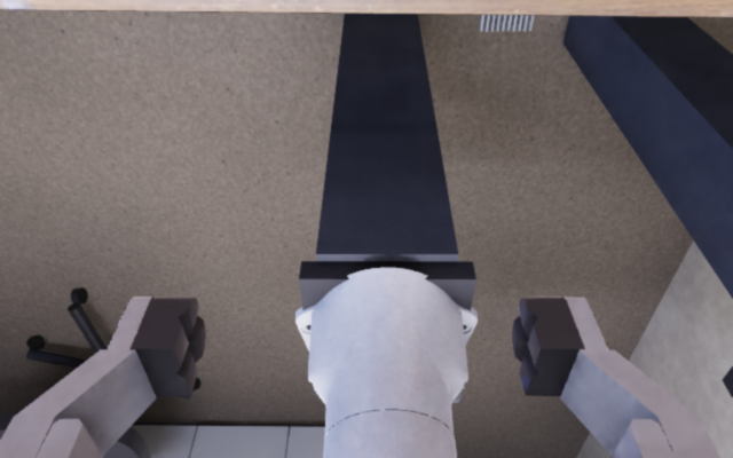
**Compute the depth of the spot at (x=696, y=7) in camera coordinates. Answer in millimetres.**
371 millimetres

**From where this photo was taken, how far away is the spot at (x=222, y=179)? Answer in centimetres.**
154 centimetres

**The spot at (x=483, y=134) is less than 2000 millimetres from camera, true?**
Yes

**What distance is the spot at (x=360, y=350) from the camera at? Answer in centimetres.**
47 centimetres

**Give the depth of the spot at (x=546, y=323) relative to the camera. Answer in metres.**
0.12 metres

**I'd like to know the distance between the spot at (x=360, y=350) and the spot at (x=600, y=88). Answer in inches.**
33 inches

